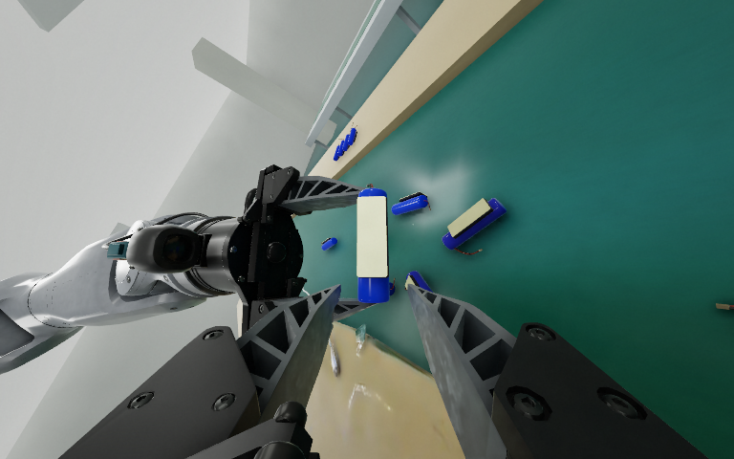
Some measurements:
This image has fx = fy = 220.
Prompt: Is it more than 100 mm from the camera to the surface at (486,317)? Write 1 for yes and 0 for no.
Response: 0

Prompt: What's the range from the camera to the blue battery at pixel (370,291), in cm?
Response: It's about 11.3 cm away.

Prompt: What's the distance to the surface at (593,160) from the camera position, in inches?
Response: That's 6.3 in.

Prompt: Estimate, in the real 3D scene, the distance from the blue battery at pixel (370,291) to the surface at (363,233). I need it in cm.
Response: Around 3.0 cm.

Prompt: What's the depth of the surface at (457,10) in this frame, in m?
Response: Depth: 0.415 m.

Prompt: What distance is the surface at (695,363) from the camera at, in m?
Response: About 0.099 m.

